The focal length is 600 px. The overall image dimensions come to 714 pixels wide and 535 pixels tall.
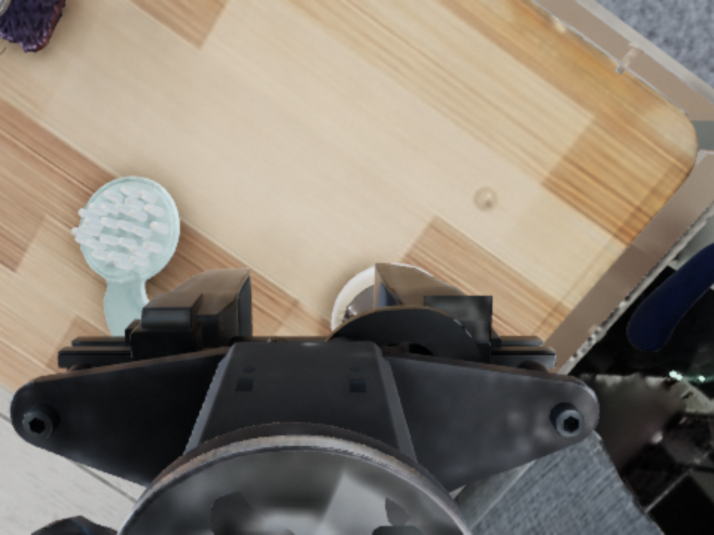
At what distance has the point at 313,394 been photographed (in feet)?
0.274

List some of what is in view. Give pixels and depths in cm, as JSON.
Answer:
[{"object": "light blue brush", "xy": [140, 223], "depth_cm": 22.7}]

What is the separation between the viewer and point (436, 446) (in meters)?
0.107

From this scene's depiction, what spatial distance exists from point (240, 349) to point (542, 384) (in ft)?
0.169

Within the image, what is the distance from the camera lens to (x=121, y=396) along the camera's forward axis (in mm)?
101

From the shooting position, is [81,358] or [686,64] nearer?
[81,358]

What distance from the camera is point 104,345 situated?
0.124m

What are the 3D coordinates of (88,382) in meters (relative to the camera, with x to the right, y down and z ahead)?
(-0.046, 0.020, 0.100)

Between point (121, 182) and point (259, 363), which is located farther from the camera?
point (121, 182)

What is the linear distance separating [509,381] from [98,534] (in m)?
0.068

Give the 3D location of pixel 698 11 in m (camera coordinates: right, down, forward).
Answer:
(0.386, -0.291, 0.709)

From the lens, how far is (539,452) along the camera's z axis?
108 millimetres

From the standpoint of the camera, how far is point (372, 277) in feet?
0.736

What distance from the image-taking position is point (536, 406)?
10.6cm

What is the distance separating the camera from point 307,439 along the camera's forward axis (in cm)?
5.6

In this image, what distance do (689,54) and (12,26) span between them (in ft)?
2.411

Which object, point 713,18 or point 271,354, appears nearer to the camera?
point 271,354

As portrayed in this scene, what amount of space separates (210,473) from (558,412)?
0.068 m
